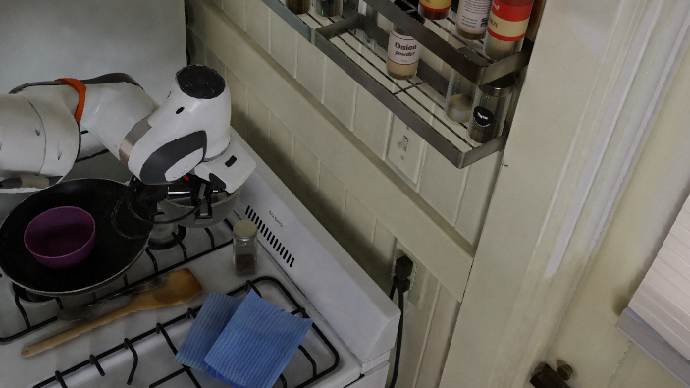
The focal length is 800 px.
Question: Camera-to-metal spoon at (71, 311) range in feet? Answer in a sentence.
Answer: From the look of it, the metal spoon at (71, 311) is 4.4 feet from the camera.

Question: Guess how far pixel (455, 331) is from the lens. Give it in feet. Answer in a sentence.
Answer: Seen from the camera, pixel (455, 331) lies at a depth of 4.1 feet.

Question: How far away from the viewer does the purple bowl at (72, 245) sit in feet? Answer in a sentence.
Answer: The distance from the camera to the purple bowl at (72, 245) comes out to 4.6 feet.

Question: Next: depth of the blue cloth at (252, 361) minus depth of pixel (568, 167). Give it in feet. Answer in a sentence.
Answer: Along the optical axis, the blue cloth at (252, 361) is offset behind pixel (568, 167) by 1.1 feet.

